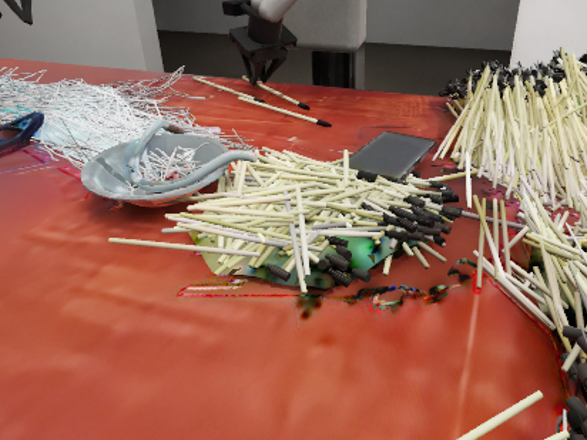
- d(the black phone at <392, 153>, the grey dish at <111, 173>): 35.5 cm.
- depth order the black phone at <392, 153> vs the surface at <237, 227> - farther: The black phone at <392, 153>.
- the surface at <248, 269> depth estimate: 52.0 cm.
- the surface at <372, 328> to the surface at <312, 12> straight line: 73.8 cm.
